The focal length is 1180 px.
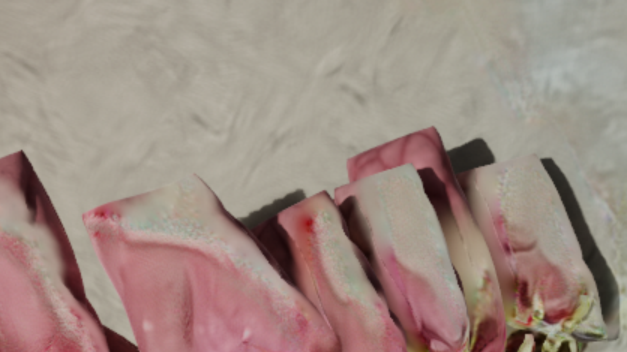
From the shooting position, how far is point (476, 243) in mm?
1370

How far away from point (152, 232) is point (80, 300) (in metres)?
0.093

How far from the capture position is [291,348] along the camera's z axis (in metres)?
1.131

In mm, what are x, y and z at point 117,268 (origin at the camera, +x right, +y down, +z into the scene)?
(-186, 89, 1144)

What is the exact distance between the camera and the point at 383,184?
135.3cm

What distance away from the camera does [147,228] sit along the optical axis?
1.165m

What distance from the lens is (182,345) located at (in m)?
1.110

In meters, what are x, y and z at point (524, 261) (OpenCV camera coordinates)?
(0.253, 0.103, 1.409)

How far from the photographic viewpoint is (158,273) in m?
1.143

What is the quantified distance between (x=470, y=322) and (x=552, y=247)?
168 mm

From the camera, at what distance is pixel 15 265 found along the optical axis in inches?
43.08

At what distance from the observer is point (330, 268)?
47.97 inches

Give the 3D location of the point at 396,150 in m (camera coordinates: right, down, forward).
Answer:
(0.103, -0.031, 1.457)

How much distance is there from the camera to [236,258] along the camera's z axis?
1.142 metres
